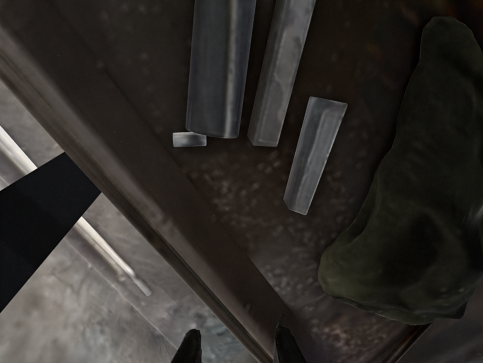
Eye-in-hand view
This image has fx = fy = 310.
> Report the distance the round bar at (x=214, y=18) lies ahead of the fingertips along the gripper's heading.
~61 mm.
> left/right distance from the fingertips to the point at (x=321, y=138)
34 mm right.
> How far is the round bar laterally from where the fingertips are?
10 mm left.
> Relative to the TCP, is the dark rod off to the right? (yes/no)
Yes.
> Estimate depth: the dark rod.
~192 mm.
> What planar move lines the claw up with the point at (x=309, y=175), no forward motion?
30 mm right, 23 mm up.
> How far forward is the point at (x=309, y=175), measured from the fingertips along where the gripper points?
~65 mm.
